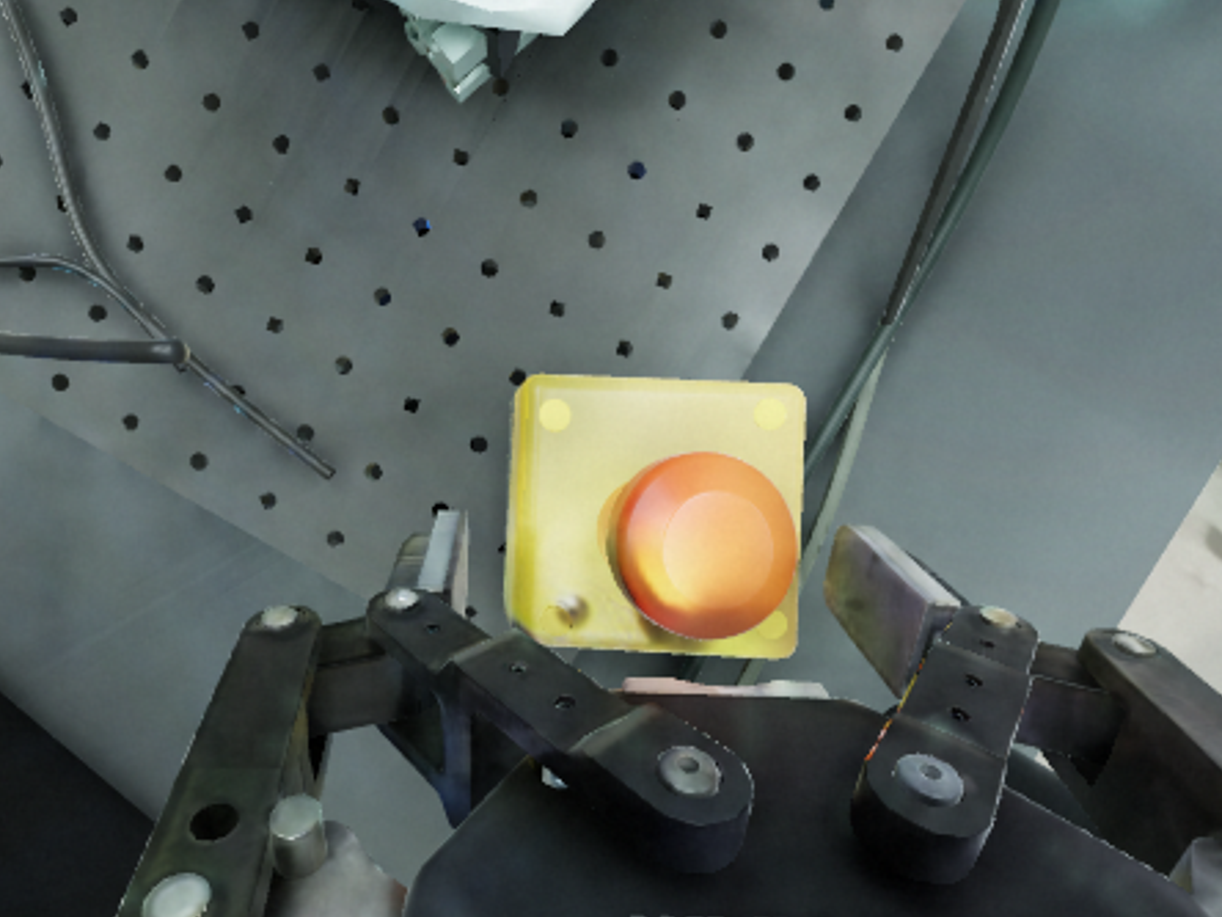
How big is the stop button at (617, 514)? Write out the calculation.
Real span ≈ 7.2 cm
Endpoints: (506, 510), (800, 521)
Span in pixels = √((800 − 506)² + (521 − 510)²) = 294 px
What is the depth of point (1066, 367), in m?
0.232
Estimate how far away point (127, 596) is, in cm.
23.3
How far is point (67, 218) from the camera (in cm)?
21.5
